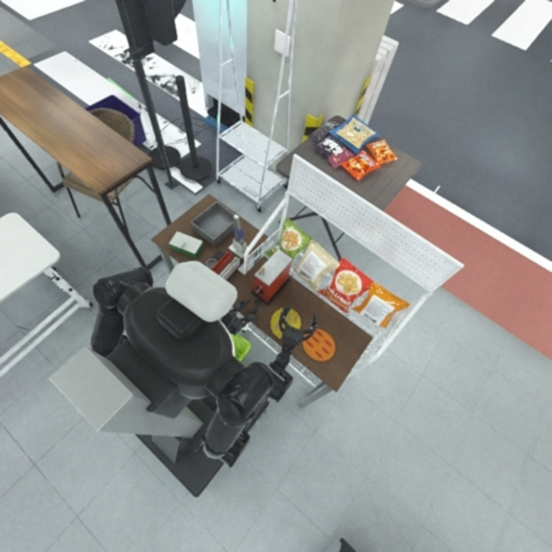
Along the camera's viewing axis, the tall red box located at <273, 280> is 1.29 metres out.
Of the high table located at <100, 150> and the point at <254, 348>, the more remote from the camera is the point at <254, 348>.
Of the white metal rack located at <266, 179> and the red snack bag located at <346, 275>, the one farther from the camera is the white metal rack.
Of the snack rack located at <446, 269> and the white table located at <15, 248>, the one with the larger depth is the white table.
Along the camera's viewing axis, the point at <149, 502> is 1.79 metres out.
